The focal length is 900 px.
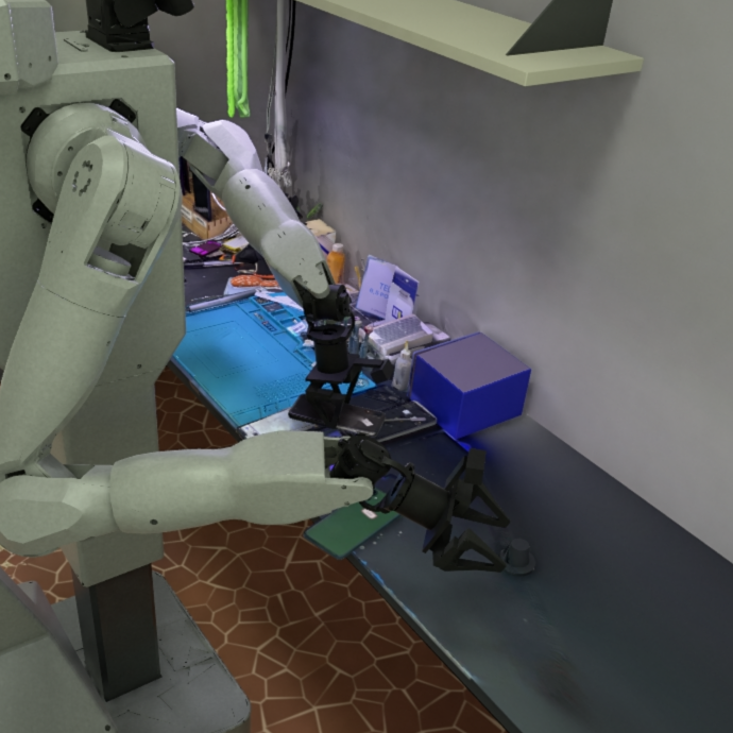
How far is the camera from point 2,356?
49.63 inches

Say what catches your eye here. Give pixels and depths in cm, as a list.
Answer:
- white blue box (403, 286): 191.1 cm

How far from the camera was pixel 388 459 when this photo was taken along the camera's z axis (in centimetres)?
113.9

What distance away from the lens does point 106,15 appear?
119.4 cm

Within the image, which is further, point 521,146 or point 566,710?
point 521,146

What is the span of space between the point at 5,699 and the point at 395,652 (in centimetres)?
100.4

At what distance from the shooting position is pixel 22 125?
114.1 centimetres

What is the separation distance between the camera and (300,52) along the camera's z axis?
2.097 meters

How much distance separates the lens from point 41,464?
114.7cm

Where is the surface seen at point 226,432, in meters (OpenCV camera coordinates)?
(-0.465, 0.222, 2.981)

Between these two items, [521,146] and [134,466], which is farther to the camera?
[521,146]

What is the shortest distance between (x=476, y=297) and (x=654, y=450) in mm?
477

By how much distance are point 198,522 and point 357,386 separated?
69.4cm

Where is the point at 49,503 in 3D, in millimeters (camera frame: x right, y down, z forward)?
(-398, 171, 1115)

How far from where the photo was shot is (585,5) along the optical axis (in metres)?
1.348

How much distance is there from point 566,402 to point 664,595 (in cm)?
41.8

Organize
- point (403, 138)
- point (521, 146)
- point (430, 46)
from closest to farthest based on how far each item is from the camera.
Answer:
point (430, 46) → point (521, 146) → point (403, 138)

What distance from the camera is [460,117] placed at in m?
1.708
